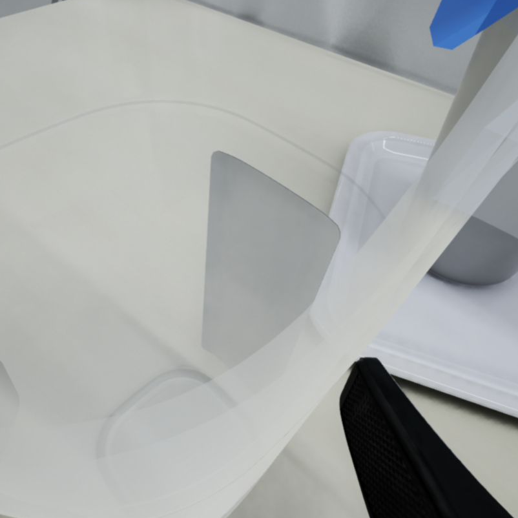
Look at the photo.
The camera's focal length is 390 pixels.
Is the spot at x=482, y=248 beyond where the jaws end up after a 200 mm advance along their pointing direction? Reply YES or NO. NO.
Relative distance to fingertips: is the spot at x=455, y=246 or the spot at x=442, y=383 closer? That's the spot at x=442, y=383.
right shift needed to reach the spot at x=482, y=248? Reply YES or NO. YES.
